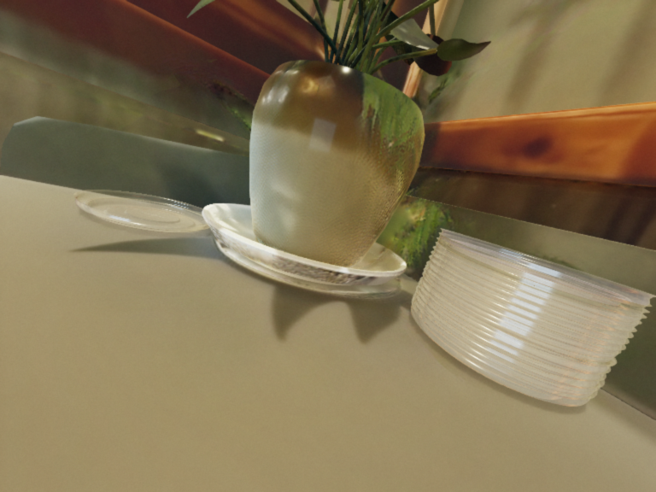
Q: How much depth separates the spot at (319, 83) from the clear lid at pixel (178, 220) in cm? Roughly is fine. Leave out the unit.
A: 7
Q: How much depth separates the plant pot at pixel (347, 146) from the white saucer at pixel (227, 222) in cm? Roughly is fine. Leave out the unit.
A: 7
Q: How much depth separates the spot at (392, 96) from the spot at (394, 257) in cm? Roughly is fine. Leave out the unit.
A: 9
